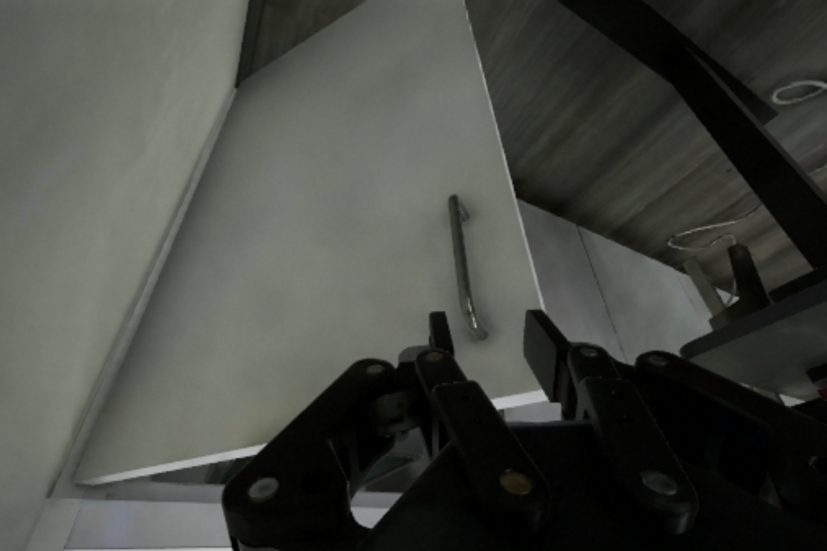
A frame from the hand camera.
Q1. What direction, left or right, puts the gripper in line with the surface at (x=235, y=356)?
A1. Left.

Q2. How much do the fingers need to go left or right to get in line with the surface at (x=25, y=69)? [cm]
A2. 19.6 centimeters to the left.

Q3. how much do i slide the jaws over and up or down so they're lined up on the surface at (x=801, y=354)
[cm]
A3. 31.7 centimeters to the right; 9.8 centimeters down.

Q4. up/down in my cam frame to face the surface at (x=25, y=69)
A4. Up.

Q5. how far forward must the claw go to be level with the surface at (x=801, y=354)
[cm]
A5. 15.4 centimeters.

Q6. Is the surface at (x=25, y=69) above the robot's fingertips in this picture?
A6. Yes.

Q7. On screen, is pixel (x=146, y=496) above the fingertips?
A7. No.

